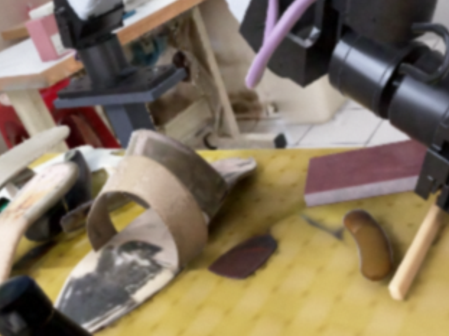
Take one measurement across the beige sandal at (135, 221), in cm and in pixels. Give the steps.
Physical span ≈ 8.3 cm
Endpoints: (98, 196), (191, 258)
Apparent span = √((191 - 98)² + (258 - 196)²) = 112 px
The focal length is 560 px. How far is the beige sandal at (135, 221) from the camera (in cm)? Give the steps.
Depth = focal length × physical span / apparent span = 560 × 8.3 / 112 = 41.5 cm
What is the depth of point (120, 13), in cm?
75.6
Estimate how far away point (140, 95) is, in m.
0.760
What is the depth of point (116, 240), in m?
0.446
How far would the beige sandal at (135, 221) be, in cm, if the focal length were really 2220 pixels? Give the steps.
Depth = focal length × physical span / apparent span = 2220 × 8.3 / 112 = 164.5 cm
